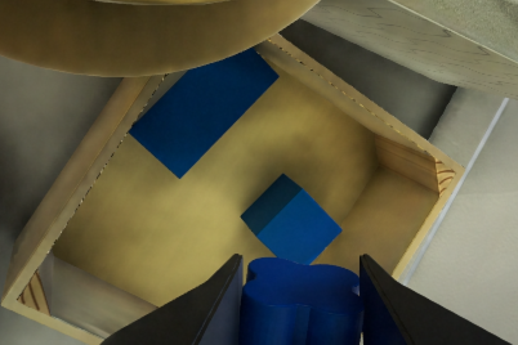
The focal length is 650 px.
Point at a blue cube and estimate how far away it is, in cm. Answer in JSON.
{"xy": [291, 218], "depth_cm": 28.1}
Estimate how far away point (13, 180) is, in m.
0.27
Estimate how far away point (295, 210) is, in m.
0.28
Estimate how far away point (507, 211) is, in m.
0.31
